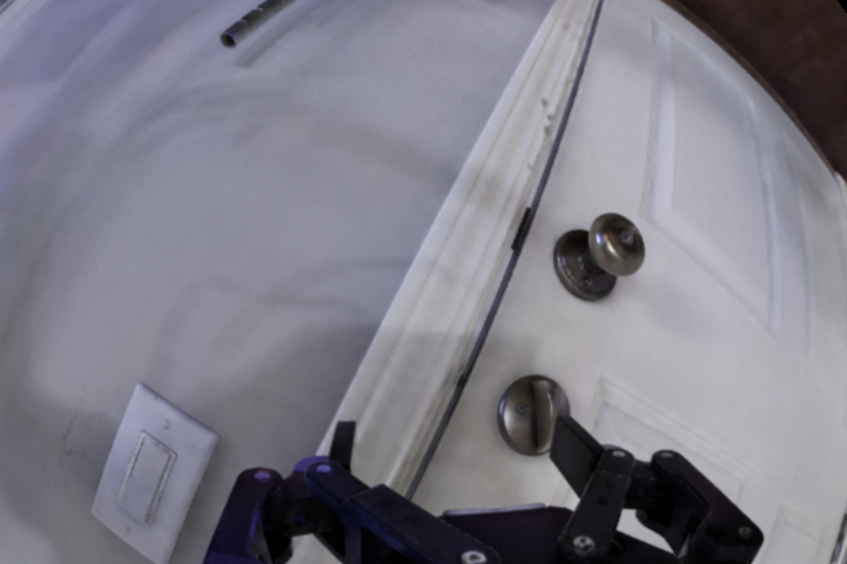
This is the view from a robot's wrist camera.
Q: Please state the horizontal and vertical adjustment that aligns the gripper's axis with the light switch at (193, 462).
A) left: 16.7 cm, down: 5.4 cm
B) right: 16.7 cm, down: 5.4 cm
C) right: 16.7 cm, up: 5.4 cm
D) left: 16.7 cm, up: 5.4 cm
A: A)
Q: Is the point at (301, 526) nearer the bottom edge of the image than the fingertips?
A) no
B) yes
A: B)
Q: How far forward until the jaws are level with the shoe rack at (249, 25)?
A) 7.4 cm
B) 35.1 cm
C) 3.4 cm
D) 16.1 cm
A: D)
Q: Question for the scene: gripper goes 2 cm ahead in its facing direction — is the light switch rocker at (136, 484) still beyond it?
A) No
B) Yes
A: B)
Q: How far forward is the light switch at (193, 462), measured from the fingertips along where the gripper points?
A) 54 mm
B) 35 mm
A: A)
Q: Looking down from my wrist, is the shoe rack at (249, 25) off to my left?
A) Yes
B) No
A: A)
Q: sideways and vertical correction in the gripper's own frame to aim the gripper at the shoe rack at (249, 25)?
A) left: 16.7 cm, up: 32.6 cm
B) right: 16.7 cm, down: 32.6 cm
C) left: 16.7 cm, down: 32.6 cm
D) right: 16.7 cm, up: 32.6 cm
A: A)
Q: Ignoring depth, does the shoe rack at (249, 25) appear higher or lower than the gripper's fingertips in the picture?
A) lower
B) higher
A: B)
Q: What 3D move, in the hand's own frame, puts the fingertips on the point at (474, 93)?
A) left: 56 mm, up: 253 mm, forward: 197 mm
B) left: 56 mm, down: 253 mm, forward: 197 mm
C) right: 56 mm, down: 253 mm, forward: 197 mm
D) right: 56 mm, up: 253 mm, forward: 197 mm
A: D)
